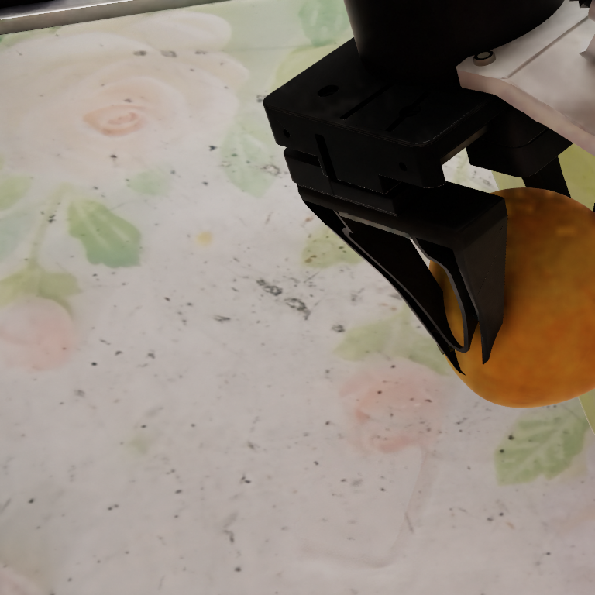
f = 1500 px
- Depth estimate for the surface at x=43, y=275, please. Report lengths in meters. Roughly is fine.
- From the viewpoint of this photo, the surface at x=43, y=275 is 0.68 meters away.
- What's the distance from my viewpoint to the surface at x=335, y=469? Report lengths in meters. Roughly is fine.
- In this image, the depth of the surface at x=335, y=469 is roughly 0.60 meters.
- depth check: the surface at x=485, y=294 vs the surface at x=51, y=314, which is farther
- Of the surface at x=485, y=294 and the surface at x=51, y=314, the more distant from the viewpoint is the surface at x=51, y=314.
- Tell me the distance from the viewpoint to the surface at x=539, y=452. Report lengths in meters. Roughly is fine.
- From the viewpoint of this photo, the surface at x=539, y=452 is 0.59 meters away.
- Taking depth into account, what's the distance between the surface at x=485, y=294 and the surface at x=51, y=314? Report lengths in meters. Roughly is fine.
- The segment joining the surface at x=485, y=294 and the surface at x=51, y=314 has a length of 0.30 meters.
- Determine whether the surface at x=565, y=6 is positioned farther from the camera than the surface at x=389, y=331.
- no
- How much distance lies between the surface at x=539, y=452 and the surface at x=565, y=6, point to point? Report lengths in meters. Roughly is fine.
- The distance from the surface at x=539, y=452 to the surface at x=565, y=6 is 0.25 meters.
